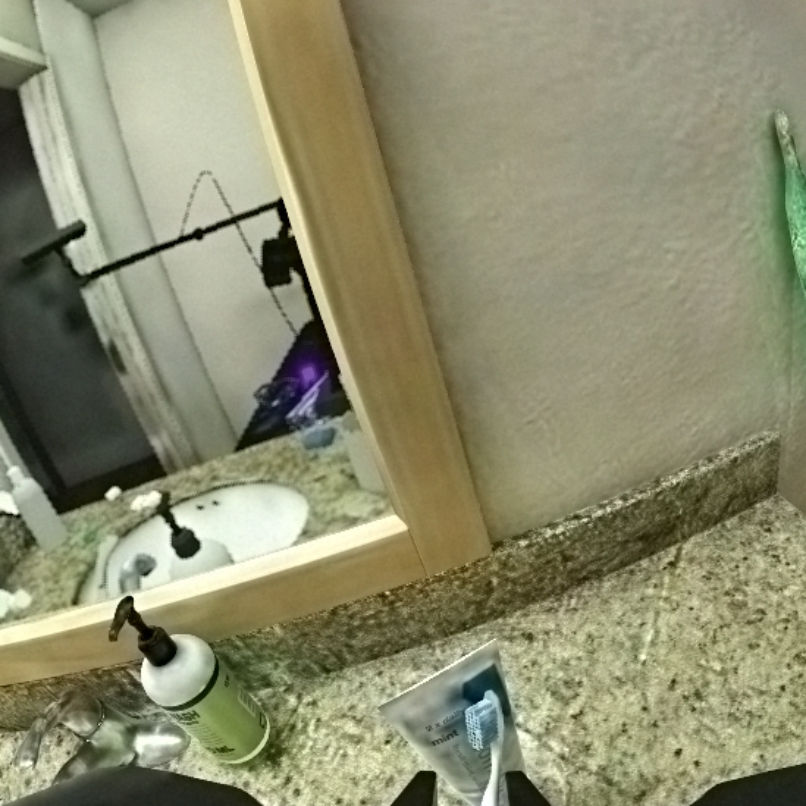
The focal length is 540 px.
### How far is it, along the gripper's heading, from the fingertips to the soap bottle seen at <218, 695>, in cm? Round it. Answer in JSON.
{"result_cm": 24}

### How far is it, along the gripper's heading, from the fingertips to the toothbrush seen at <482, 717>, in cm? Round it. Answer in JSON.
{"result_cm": 10}

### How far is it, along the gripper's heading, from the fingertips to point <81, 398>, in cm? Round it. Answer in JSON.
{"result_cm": 22}

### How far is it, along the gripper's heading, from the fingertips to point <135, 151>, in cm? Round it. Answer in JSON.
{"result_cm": 18}

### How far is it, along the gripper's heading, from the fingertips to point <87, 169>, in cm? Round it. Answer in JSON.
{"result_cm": 17}

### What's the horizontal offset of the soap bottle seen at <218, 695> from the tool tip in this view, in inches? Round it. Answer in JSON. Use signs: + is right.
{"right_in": -8}

